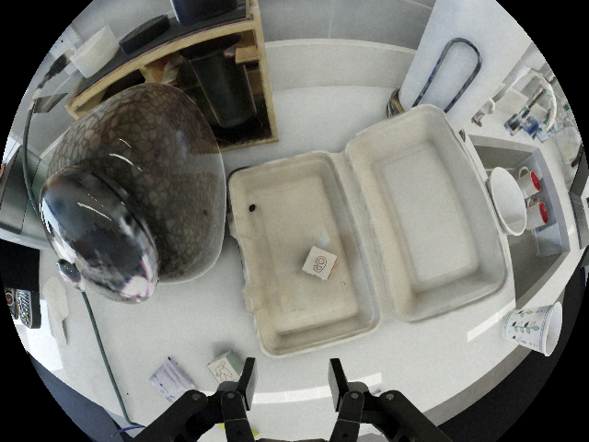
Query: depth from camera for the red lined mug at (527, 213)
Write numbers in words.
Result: forty centimetres
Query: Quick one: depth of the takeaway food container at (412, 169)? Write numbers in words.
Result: twenty-four centimetres
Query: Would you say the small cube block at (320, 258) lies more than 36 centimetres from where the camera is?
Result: no
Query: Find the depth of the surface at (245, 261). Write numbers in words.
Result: twenty-three centimetres
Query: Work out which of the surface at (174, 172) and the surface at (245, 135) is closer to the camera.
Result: the surface at (174, 172)
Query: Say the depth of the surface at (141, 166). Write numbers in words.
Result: ten centimetres
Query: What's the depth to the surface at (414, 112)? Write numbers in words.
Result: twenty-one centimetres
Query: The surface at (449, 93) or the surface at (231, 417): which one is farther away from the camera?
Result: the surface at (449, 93)
